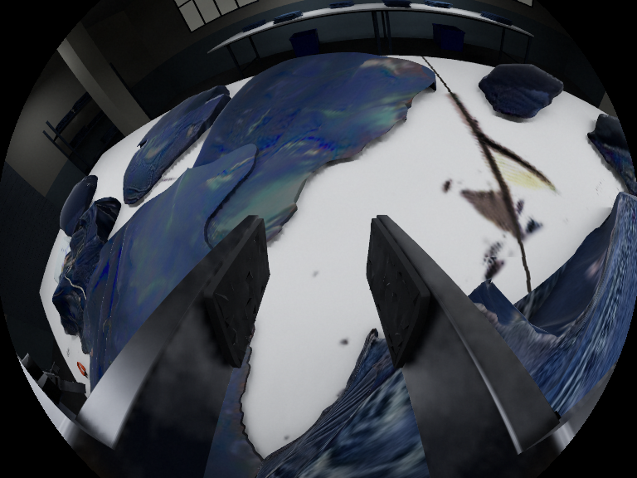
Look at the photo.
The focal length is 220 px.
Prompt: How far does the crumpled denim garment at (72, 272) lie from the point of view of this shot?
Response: 34.7 cm

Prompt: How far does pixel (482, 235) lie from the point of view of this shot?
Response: 25.9 cm

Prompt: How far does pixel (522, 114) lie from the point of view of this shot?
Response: 31.7 cm

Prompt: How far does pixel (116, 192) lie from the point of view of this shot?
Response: 62.9 cm

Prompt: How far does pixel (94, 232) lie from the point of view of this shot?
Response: 42.2 cm

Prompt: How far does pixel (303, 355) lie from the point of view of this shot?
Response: 24.7 cm

